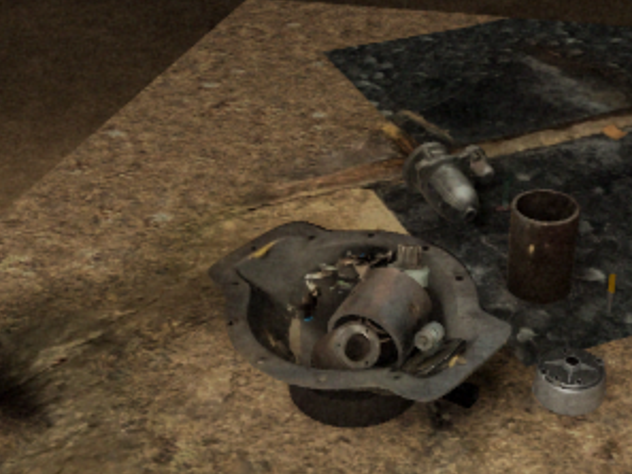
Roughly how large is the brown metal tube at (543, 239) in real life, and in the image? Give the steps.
True size ≈ 19.1 cm
Edges: (538, 303), (547, 189)
Size in pixels = √((547 - 538)² + (303 - 189)²) = 114 px
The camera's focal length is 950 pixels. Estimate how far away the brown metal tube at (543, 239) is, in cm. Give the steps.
Distance from the camera = focal length · true size / size in pixels = 950 · 19.1 / 114 = 159.2 cm
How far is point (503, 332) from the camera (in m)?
1.262
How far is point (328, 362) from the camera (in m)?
1.242
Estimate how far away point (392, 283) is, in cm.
130.9
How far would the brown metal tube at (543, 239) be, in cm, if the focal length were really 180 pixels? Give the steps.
Distance from the camera = focal length · true size / size in pixels = 180 · 19.1 / 114 = 30.2 cm
